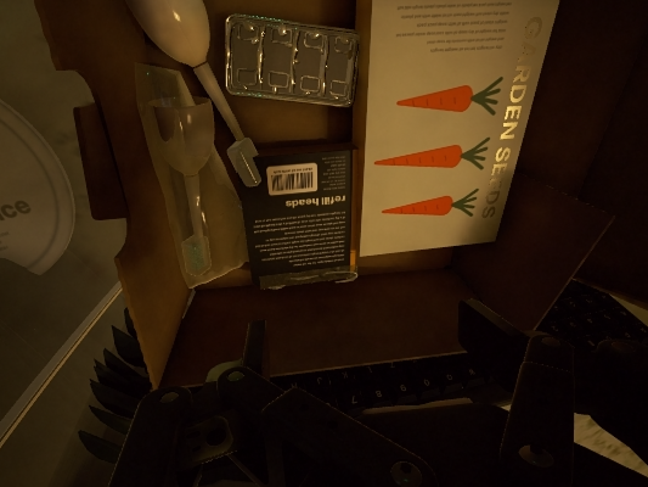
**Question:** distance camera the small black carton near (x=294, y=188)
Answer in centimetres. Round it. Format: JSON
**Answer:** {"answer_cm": 24}

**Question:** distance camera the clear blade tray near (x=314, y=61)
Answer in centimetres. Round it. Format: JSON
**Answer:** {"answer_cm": 21}

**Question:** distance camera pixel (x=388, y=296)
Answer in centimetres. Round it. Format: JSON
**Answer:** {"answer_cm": 29}

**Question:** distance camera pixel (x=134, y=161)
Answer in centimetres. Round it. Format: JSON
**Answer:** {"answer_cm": 18}

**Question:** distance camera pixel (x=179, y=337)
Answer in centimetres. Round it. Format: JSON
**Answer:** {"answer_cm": 24}

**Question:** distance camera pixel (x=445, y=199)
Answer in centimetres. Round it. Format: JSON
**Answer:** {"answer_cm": 26}

